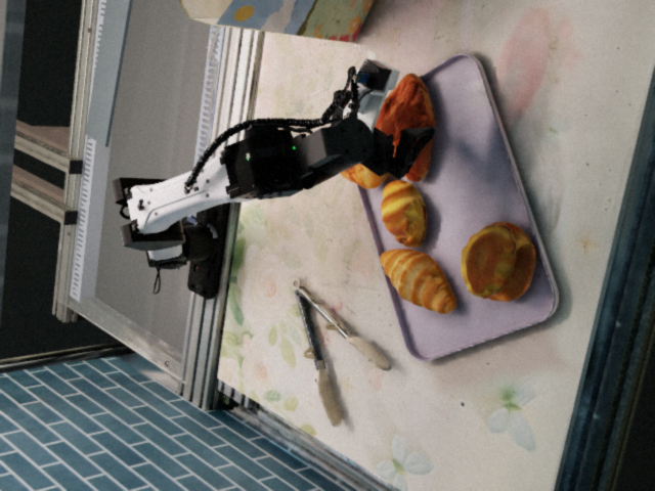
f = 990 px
Q: What's the depth to the yellow brown bread seen at 480,256 in m?
A: Along the camera's viewing axis, the yellow brown bread seen at 480,256 is 1.27 metres out.
Q: What's the length of the vector from the yellow brown bread seen at 480,256 to the striped golden croissant seen at 416,269 in m?
A: The real-world distance between the yellow brown bread seen at 480,256 and the striped golden croissant seen at 416,269 is approximately 0.13 metres.
Q: Between the surface at 4,467 and the surface at 373,402, what's the distance in m?
A: The straight-line distance between the surface at 4,467 and the surface at 373,402 is 0.57 metres.
Q: Depth reading at the striped golden croissant seen at 416,269 in m?
A: The depth of the striped golden croissant seen at 416,269 is 1.38 metres.
Q: How far away does the surface at 278,391 sit from the point where this was shot in m?
A: The surface at 278,391 is at a depth of 1.67 metres.
Q: camera to the surface at 351,282 distance pls
Answer in m.
A: The range from the camera to the surface at 351,282 is 1.53 metres.
Q: For the surface at 373,402 and the surface at 543,336, whose distance to the camera is larger?
A: Of the pair the surface at 373,402 and the surface at 543,336, the one farther out is the surface at 373,402.
Q: Camera-wise, the surface at 594,51 or the surface at 243,94, which is closer?
A: Measured from the camera, the closer of the surface at 594,51 and the surface at 243,94 is the surface at 594,51.
